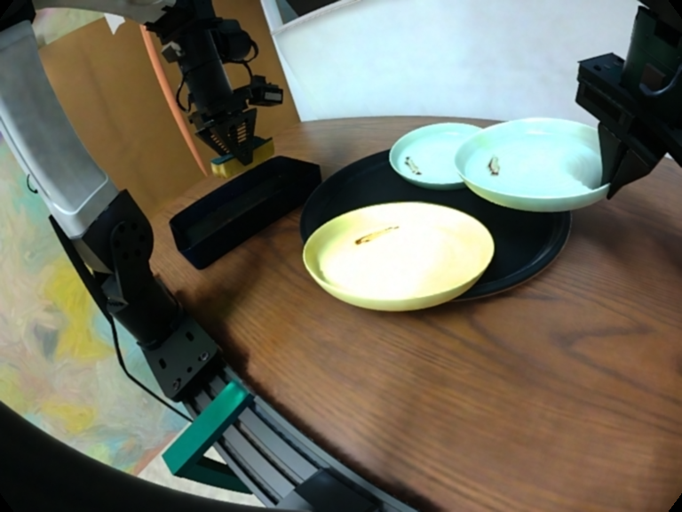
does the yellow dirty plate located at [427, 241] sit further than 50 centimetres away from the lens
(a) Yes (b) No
b
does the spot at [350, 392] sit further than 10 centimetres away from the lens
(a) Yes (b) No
a
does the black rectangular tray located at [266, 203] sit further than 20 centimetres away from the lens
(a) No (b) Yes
b
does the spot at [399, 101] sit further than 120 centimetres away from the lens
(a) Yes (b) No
b
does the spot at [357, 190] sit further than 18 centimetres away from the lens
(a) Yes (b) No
a
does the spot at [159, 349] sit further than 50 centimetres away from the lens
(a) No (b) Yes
a
